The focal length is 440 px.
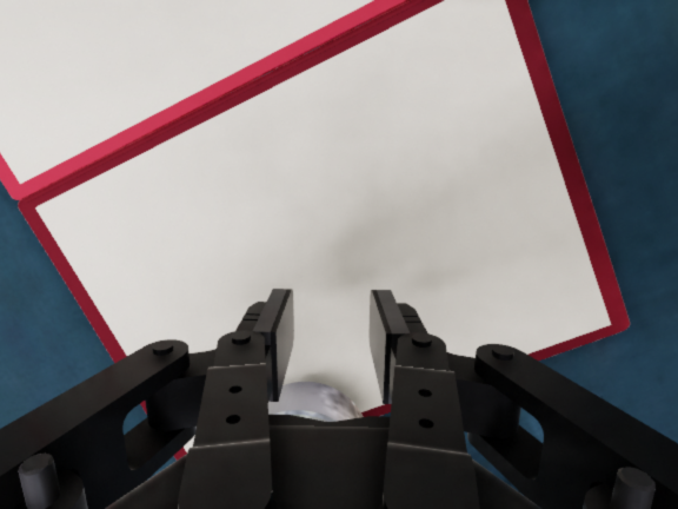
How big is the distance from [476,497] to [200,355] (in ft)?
0.260

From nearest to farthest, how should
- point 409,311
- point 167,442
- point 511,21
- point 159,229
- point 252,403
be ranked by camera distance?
point 252,403 → point 167,442 → point 409,311 → point 511,21 → point 159,229

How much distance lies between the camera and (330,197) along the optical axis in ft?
0.601

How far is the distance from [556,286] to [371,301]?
0.295 feet

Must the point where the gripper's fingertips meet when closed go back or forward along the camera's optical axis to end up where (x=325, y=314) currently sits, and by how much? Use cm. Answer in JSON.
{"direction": "forward", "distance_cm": 4.4}

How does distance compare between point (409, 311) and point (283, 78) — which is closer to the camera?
point (409, 311)

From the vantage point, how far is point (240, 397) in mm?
81

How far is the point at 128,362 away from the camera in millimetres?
101

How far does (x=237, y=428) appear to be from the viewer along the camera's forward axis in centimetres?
7.2

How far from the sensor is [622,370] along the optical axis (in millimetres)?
207

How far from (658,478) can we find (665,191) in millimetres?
153

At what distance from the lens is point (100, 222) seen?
7.34 inches

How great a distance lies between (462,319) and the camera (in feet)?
0.647

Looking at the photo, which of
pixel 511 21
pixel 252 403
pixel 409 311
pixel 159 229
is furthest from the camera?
pixel 159 229

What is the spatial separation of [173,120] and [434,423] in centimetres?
15.5

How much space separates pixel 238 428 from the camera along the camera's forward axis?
72mm

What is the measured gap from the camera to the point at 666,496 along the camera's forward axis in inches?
2.76

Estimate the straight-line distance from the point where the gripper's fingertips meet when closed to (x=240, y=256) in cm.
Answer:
5.9

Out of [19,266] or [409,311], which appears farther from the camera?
[19,266]

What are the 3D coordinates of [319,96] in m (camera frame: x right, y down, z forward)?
(-0.008, -0.062, 0.173)

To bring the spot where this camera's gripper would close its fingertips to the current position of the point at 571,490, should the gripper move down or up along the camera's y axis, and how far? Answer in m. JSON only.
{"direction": "down", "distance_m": 0.021}

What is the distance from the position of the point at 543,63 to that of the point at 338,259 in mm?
109

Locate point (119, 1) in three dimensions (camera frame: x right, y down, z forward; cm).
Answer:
(-8.3, -9.5, 16.2)

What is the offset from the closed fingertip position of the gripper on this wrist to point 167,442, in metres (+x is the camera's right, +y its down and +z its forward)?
(-0.038, 0.022, -0.049)

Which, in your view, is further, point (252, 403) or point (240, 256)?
point (240, 256)

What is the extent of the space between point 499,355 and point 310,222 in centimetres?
10.2

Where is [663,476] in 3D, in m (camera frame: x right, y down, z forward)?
(0.051, 0.035, 0.072)
